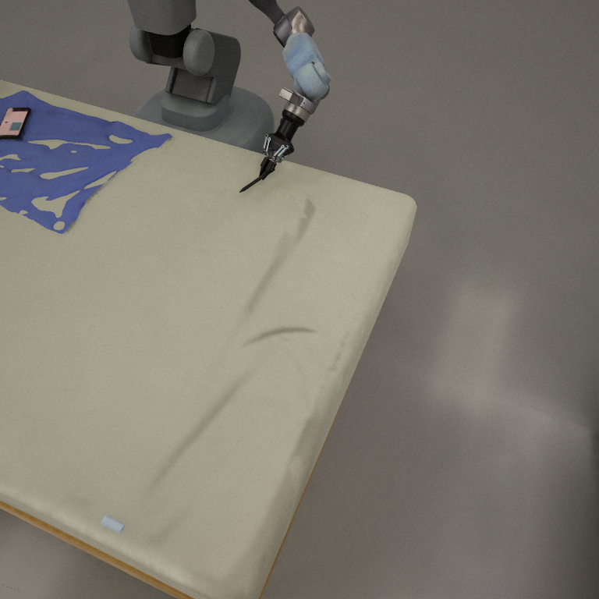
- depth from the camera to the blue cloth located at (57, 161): 5.4 feet.
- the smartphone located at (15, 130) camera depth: 5.6 feet.
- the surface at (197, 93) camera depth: 6.8 feet.
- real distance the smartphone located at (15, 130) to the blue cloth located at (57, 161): 0.7 feet.
